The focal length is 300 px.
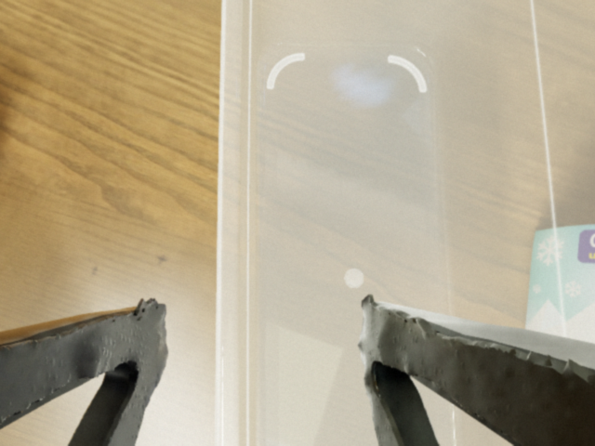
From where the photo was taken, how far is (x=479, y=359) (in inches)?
1.28

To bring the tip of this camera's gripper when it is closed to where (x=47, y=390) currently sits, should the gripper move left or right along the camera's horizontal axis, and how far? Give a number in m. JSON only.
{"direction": "left", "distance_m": 0.022}

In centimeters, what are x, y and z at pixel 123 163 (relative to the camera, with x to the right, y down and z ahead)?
(-10.5, -3.5, 17.0)

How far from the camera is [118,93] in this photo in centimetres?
17.4

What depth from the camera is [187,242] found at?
17.1cm

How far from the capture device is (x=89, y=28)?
176 millimetres

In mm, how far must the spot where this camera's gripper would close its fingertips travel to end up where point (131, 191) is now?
140

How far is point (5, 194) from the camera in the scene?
16.0cm

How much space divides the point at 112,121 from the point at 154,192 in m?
0.051

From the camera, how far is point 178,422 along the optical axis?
0.161 m

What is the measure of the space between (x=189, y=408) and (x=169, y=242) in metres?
0.093

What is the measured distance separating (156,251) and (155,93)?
97 mm

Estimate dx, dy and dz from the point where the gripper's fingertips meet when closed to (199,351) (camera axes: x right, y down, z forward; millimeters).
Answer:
(-48, 48, 94)

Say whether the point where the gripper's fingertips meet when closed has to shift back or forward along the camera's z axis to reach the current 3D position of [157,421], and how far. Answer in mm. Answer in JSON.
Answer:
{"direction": "forward", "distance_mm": 87}

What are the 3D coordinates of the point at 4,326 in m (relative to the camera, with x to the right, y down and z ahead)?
(-0.164, 0.058, 0.154)

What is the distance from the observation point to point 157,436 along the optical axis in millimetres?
159

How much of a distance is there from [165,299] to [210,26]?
17.2 cm

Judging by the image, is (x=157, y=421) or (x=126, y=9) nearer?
(x=157, y=421)

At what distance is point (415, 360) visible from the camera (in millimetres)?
45

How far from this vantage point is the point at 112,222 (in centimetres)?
16.6

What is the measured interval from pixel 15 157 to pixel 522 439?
0.237 metres

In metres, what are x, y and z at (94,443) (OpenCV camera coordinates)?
(-0.034, 0.037, 0.048)

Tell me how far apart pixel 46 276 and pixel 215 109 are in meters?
0.138
